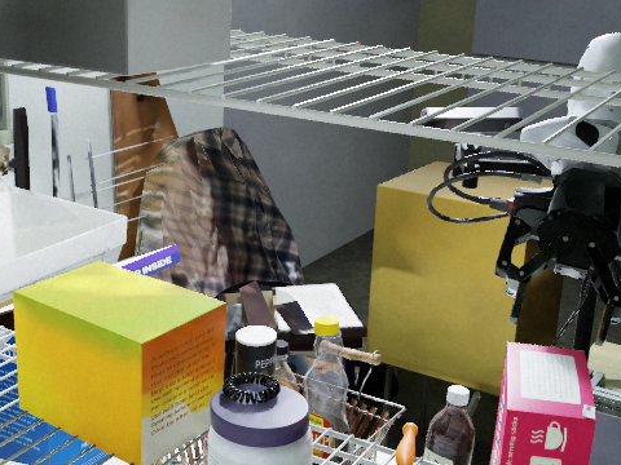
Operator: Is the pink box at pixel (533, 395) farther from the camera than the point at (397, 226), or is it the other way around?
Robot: The point at (397, 226).
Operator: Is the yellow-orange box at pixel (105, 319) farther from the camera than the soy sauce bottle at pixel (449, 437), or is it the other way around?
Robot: The soy sauce bottle.
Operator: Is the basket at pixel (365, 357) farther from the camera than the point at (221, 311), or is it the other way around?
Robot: The basket at pixel (365, 357).
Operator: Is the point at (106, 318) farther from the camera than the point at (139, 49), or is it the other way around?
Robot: The point at (106, 318).
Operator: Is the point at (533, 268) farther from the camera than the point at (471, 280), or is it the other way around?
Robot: The point at (471, 280).
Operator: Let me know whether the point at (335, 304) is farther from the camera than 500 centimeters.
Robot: No.
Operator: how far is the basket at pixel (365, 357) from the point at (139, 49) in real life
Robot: 99.2 centimeters.
